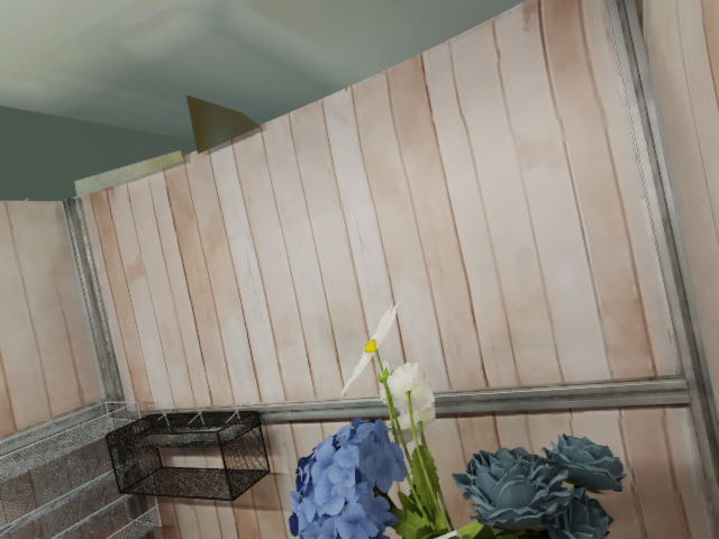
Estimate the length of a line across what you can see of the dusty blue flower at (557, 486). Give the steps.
Real size: about 17.5 cm
Endpoints: (457, 486), (622, 486)
Apparent size = 622 - 457 = 165 px
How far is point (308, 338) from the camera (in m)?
0.935
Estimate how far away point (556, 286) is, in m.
0.708
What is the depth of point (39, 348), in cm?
105.5
